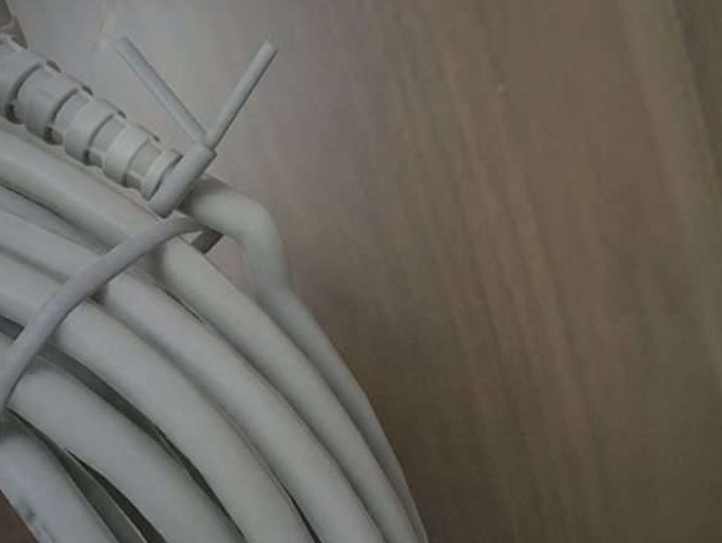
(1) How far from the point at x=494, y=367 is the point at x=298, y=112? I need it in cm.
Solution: Around 7.9 cm.
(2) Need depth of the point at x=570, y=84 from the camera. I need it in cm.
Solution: The camera is 18.5 cm from the point at x=570, y=84.
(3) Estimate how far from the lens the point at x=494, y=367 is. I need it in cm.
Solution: It's 18.5 cm away.
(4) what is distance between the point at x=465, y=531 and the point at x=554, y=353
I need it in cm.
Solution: I'd say 4.9 cm.
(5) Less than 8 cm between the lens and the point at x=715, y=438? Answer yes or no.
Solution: no
